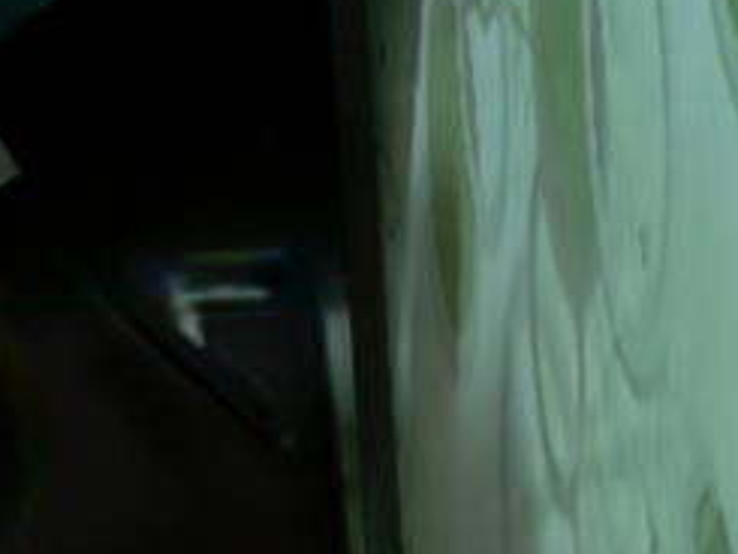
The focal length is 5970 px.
<question>In this picture, how far from the camera is point column 727, row 377? Reply in plain English.</question>
<answer>Relative to the camera, point column 727, row 377 sits at a depth of 1.14 m.</answer>
<question>In this picture, how far from the camera is point column 230, row 88? Reply in plain English.</question>
<answer>Relative to the camera, point column 230, row 88 sits at a depth of 1.65 m.</answer>
<question>In this picture, how far from the camera is point column 344, row 456? Reply in plain English.</question>
<answer>Relative to the camera, point column 344, row 456 sits at a depth of 1.64 m.</answer>
